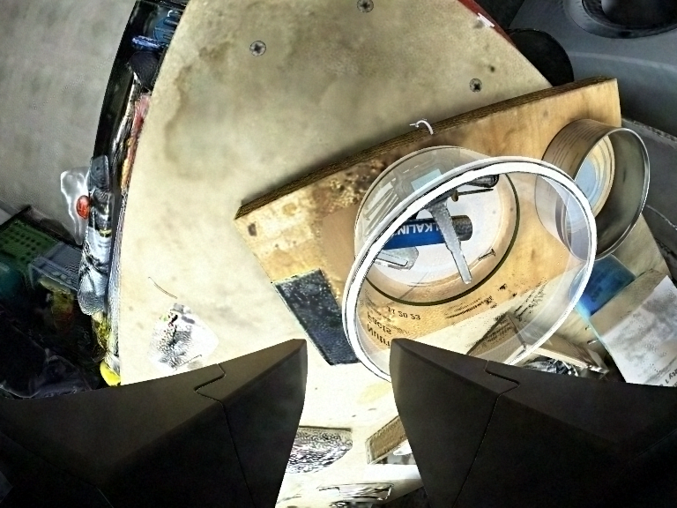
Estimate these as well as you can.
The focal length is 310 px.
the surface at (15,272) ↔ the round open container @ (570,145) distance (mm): 1573
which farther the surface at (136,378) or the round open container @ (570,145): surface at (136,378)
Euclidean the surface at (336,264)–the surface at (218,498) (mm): 154
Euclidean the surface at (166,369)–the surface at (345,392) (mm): 177
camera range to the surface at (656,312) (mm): 142
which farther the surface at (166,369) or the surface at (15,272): surface at (15,272)
